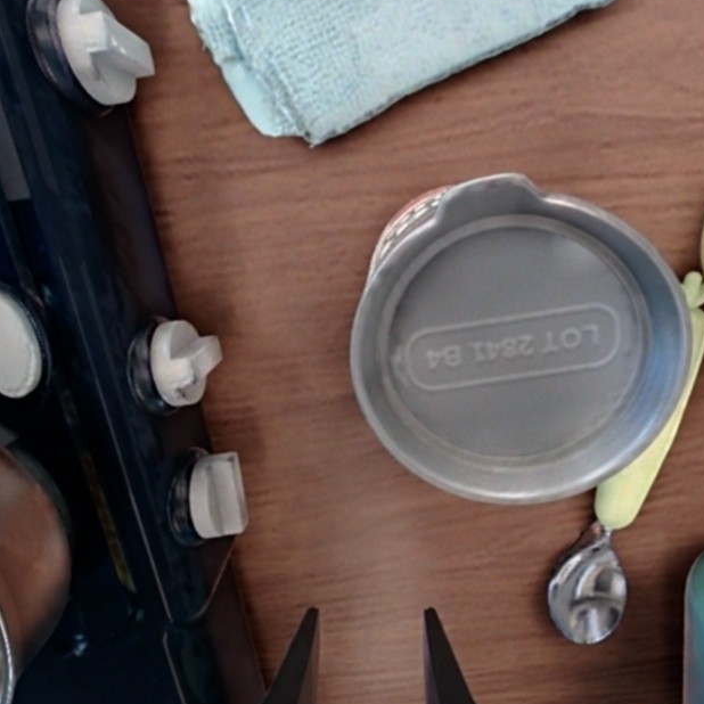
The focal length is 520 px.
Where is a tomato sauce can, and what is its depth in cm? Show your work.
Location: (490, 285)
Edges: (366, 284), (674, 410)
Apparent span = √((674 − 366)² + (410 − 284)²) = 333 px
Real span ≈ 6.7 cm
Distance = focal length × real span ÷ apparent span = 520 × 6.7 ÷ 333 = 10.5 cm
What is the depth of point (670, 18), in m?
0.160
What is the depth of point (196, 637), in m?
0.176
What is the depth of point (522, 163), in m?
0.172
